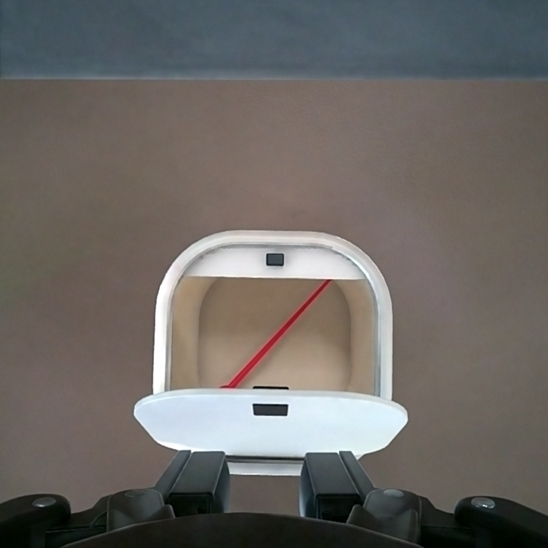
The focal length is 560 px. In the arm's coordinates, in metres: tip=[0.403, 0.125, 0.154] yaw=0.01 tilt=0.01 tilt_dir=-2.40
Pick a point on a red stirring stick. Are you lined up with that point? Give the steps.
Red stirring stick: pixel (245, 372)
Spot straight below the gripper: (269, 433)
Gap right in the picture ≈ -0.020 m
Gap up in the picture ≈ 0.013 m
Picture right, in the arm's axes = (cos(yaw), sin(yaw)) = (cos(0.01), sin(0.01)) = (1.000, 0.010)
Picture up, in the arm's axes = (-sin(yaw), cos(yaw)) = (-0.010, 1.000)
Move = gap right × picture right + gap up × picture up = -0.020 × (1.000, 0.010) + 0.013 × (-0.010, 1.000) = (-0.020, 0.013) m
Goal = tip + move = (0.403, 0.125) + (-0.020, 0.013) = (0.383, 0.138) m
Distance to move = √((-0.020)² + 0.013²) = 0.024 m
Lined up (within 0.02 m)? 0.024 ≥ 0.02, so no
